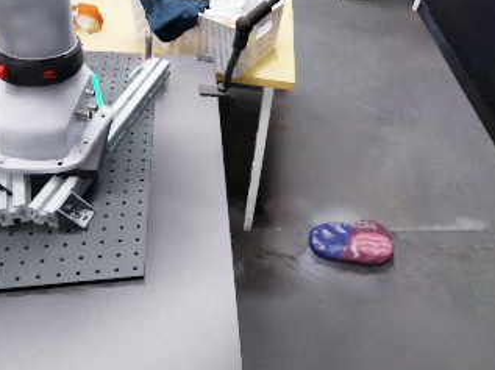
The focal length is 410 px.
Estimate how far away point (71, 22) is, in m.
0.625
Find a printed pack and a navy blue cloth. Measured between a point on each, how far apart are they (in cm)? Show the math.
Printed pack: at (361, 242), depth ≈ 167.7 cm
Navy blue cloth: at (178, 16), depth ≈ 106.5 cm
Offset in the image plane ≈ 92.0 cm
Depth offset = 167.7 − 106.5 = 61.2 cm
Distance = √(offset in the image plane² + depth offset²) = √(92.0² + 61.2²) = 110.5 cm
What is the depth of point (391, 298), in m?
1.593
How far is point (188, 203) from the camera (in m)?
0.724
